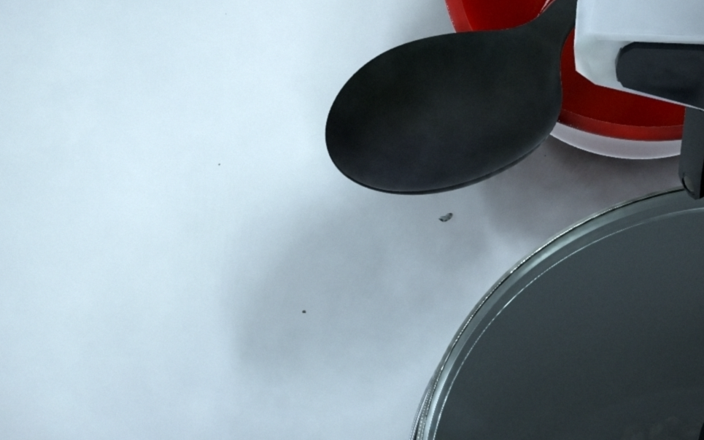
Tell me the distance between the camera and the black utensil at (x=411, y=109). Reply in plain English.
Seen from the camera, the black utensil at (x=411, y=109) lies at a depth of 103.1 cm.

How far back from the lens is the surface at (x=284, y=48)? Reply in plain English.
The range from the camera to the surface at (x=284, y=48) is 112.6 cm.

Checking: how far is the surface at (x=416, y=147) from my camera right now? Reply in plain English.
The camera is separated from the surface at (x=416, y=147) by 102.0 cm.

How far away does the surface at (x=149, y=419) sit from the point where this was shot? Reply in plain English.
In this image, the depth of the surface at (x=149, y=419) is roughly 102.6 cm.

